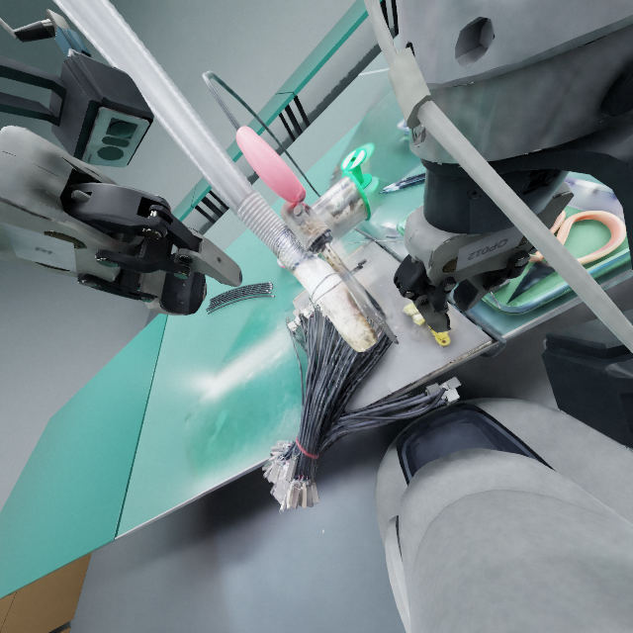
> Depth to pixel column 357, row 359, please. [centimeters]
approximately 27.2 centimeters
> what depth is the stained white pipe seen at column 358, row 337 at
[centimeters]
approximately 19.2 centimeters
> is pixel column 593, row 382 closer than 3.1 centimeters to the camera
no
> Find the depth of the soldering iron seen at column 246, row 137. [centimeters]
approximately 15.6 centimeters
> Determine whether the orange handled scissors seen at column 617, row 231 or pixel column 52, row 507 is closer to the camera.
the orange handled scissors seen at column 617, row 231
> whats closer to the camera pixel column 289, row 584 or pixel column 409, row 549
pixel column 409, row 549
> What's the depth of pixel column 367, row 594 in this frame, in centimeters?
approximately 68.0 centimeters
